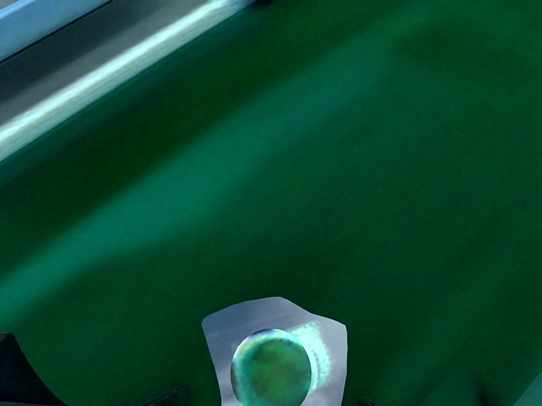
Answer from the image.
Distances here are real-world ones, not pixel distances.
[INFO] direct distance pixel 428,209–pixel 366,155: 5 cm
[INFO] pixel 12,17 observed depth: 21 cm
[INFO] farther from viewpoint pixel 367,12 vs pixel 387,237: Pixel 367,12
[INFO] nearest pick (pixel 149,92, pixel 283,334): Pixel 283,334
[INFO] Euclidean distance pixel 283,334 to pixel 367,12: 24 cm
[INFO] sensor-to-pixel 428,209 distance: 19 cm
[INFO] pixel 366,155 depth from viewpoint: 20 cm
